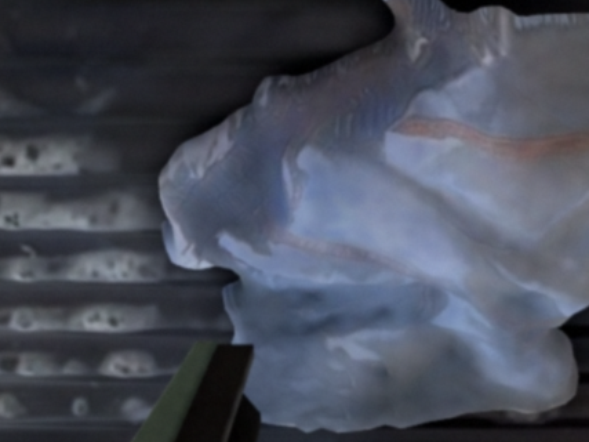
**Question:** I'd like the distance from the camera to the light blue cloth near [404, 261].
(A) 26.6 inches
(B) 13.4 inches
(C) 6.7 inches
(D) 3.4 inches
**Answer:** C

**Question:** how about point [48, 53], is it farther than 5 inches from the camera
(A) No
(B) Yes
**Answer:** B

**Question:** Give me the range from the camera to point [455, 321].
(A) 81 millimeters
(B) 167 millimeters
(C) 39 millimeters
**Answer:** B

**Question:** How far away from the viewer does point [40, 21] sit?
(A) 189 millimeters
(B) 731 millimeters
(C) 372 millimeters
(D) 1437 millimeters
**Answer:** A

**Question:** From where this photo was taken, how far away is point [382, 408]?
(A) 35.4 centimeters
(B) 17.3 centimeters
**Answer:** B

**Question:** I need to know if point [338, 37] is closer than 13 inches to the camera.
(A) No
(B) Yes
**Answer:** B

